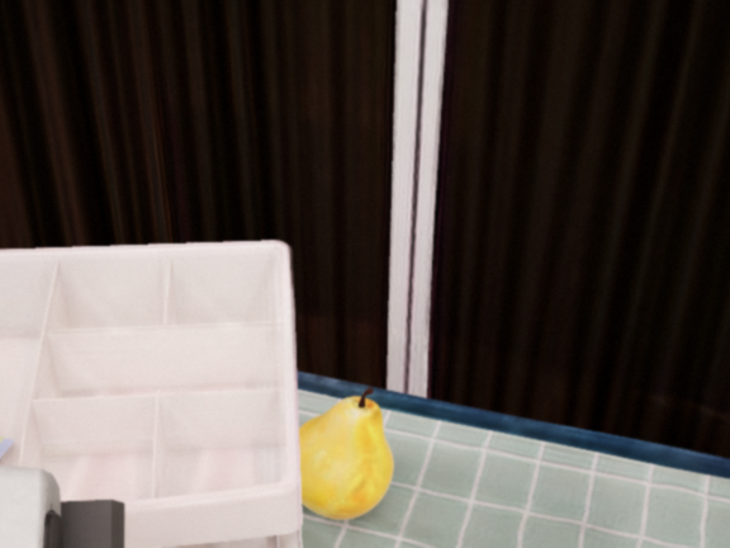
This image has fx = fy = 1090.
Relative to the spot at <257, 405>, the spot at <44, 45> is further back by 38 cm.
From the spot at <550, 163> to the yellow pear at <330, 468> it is 31 cm.
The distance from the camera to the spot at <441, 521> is 75 cm.
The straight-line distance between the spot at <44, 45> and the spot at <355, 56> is 26 cm.
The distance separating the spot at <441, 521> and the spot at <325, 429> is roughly 11 cm.
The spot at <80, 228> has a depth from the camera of 102 cm.
